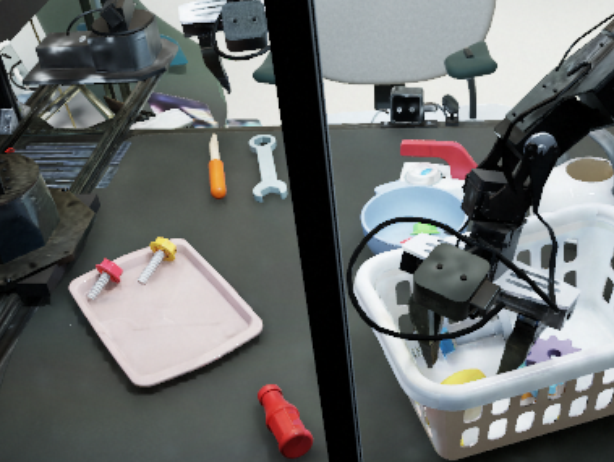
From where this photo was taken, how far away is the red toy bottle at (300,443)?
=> 30.3 inches
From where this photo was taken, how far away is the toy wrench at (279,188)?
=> 44.8 inches
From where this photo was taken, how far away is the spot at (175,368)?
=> 34.5 inches
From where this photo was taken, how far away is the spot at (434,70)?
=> 72.8 inches
